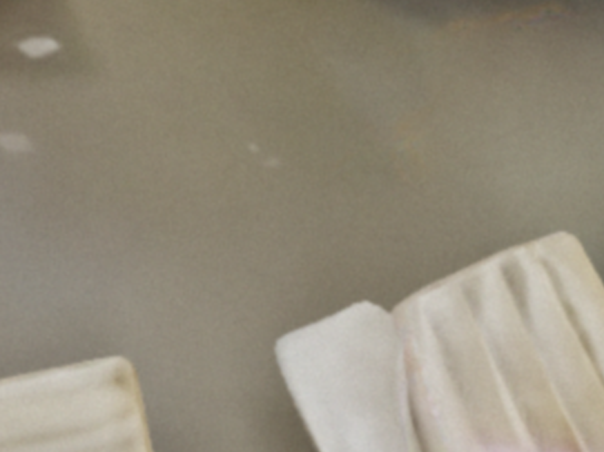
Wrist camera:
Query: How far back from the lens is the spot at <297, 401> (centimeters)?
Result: About 32.4 centimeters
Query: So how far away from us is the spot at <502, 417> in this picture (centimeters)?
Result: About 31.8 centimeters
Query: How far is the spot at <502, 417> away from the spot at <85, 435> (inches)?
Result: About 4.4 inches
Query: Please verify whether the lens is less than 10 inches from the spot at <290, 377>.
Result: Nope
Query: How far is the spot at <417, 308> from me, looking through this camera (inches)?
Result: About 13.1 inches
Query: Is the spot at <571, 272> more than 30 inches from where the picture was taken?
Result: Nope
